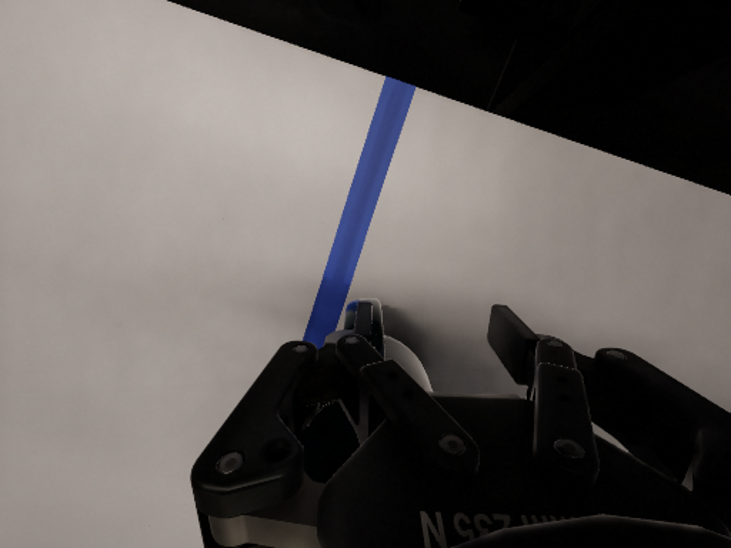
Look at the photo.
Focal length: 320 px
how far to strafe and how far to raise or lower to aim at point (2, 256)
a. left 338 mm, up 6 mm b. right 338 mm, up 6 mm
Answer: a.
What's the approach-axis offset to point (2, 256) from the fingertips?
a. 23 mm b. 187 mm c. 93 mm d. 47 mm
Answer: c.
Horizontal alignment with point (166, 46) requires moving which way, left or right?
a. right b. left
Answer: b.
Which way should I jog the tool to line it up with point (693, 57), left or right?
a. left b. right
Answer: b.
